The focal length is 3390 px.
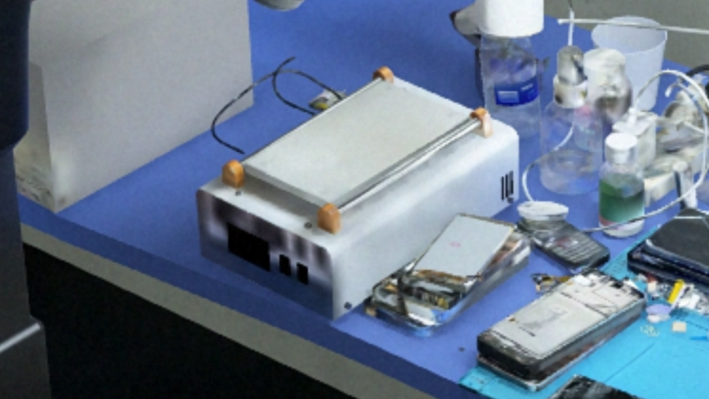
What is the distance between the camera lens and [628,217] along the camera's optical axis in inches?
136.25

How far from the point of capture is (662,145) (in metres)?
3.580

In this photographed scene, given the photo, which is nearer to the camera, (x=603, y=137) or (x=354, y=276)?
(x=354, y=276)

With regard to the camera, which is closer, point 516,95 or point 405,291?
point 405,291

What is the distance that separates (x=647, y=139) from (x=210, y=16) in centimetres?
48.9

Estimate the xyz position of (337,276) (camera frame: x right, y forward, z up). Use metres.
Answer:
(-0.017, 3.333, -0.076)

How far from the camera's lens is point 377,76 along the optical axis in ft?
11.627

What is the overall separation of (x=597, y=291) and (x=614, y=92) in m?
0.308

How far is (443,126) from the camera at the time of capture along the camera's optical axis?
11.329 feet

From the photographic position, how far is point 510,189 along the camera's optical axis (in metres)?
3.507

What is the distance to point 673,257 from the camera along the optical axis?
11.084 feet

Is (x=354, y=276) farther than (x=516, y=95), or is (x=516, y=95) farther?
(x=516, y=95)

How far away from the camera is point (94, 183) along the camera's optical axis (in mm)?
3580

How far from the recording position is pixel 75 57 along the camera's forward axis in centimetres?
348.9

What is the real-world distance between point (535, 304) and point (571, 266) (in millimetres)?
98

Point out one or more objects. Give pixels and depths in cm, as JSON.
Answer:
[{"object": "clear plastic bottle", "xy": [569, 162], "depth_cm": 351.9}, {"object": "white heated separation platform", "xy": [400, 173], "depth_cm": 339.0}]

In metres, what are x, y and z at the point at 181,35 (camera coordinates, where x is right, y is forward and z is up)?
(-0.184, 3.597, 0.175)

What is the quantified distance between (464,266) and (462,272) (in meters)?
0.011
